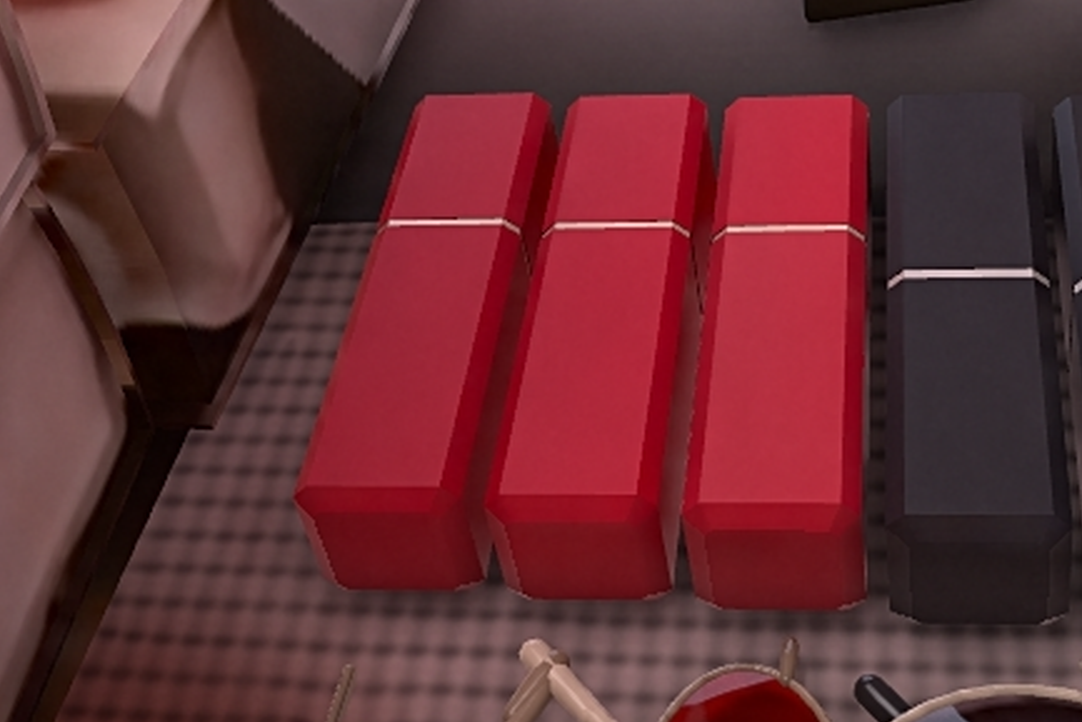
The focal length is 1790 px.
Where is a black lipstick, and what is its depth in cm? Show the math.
Position in the image: (983, 228)
Edges: (887, 191), (1041, 189)
Span in pixels = √((1041 - 887)² + (191 - 189)²) = 154 px
True span ≈ 2.1 cm
Depth = focal length × true span / span in pixels = 1790 × 2.1 / 154 = 24.4 cm
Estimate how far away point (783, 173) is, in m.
0.245
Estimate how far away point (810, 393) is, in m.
0.215
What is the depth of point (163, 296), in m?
0.237
